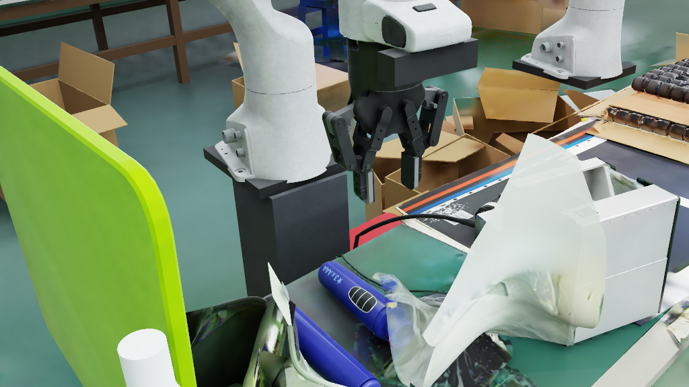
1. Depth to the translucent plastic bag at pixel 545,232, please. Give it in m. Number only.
0.537
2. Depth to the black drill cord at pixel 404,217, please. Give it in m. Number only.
0.951
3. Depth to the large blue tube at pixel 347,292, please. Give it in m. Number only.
0.752
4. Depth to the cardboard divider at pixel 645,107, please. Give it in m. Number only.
1.215
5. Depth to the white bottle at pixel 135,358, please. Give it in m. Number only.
0.332
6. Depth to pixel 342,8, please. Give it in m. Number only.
0.611
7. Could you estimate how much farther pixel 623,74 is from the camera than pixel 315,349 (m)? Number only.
0.805
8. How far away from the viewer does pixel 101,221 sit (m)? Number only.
0.421
